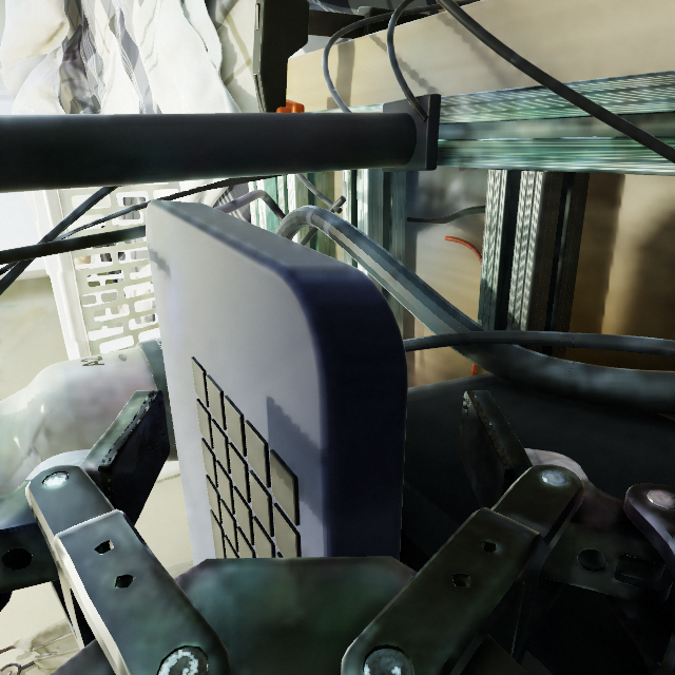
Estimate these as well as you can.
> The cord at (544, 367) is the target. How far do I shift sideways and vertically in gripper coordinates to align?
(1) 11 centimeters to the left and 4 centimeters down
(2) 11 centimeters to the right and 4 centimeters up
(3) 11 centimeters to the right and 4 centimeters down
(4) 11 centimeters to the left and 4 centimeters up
3
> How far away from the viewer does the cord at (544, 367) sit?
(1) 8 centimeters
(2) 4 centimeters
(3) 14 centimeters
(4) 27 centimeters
4
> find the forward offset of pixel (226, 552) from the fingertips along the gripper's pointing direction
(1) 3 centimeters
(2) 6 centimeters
1
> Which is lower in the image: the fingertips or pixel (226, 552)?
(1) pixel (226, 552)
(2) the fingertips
1
